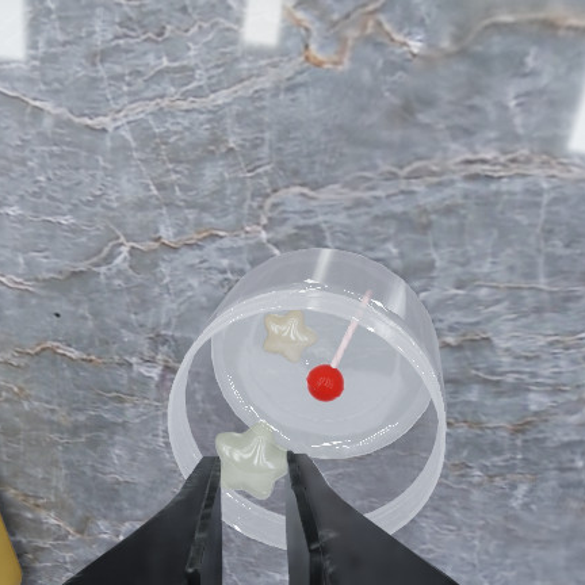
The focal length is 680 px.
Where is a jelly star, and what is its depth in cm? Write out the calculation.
Position in the image: (245, 458)
Edge pixels: (249, 427), (259, 499)
Size in the image = sqrt((259 - 249)**2 + (499 - 427)**2) = 73 px
Actual size ~ 1.8 cm
Distance = focal length * actual size / size in the image = 680 * 1.8 / 73 = 16.8 cm
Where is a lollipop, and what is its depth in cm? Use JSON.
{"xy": [320, 381], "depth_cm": 23.6}
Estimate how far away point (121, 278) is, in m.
0.259
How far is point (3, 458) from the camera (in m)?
0.299
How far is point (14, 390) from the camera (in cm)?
28.6
